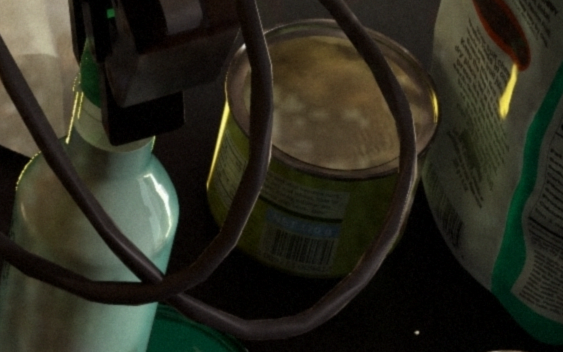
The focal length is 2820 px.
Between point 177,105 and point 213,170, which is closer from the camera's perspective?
point 177,105

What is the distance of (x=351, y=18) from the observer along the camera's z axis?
23.06 inches

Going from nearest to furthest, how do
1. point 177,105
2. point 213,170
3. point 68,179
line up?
point 68,179 → point 177,105 → point 213,170

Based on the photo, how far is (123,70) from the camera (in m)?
0.702

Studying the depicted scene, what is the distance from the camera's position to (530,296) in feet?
3.630

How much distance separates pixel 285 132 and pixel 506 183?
88mm

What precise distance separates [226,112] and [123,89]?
39.6 cm

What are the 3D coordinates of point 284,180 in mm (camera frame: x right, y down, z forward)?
(1, 2, 1086)

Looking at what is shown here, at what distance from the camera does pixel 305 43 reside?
1126 mm

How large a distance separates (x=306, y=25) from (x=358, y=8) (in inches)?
4.07

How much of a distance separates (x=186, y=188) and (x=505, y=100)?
15.3cm

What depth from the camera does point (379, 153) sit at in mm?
1093

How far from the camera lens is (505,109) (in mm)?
1056

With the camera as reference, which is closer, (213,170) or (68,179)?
(68,179)

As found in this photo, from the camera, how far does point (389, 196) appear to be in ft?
3.605

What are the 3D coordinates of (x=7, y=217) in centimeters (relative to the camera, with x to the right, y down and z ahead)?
(-10.9, 1.6, 111.8)

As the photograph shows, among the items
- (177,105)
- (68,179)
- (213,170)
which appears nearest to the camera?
(68,179)

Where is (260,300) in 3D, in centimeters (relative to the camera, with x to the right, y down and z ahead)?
(-0.8, 4.9, 111.2)

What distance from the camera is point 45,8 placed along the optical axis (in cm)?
118.9

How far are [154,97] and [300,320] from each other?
0.583 feet

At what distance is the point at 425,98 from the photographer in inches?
44.04

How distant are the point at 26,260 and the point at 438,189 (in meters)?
0.590
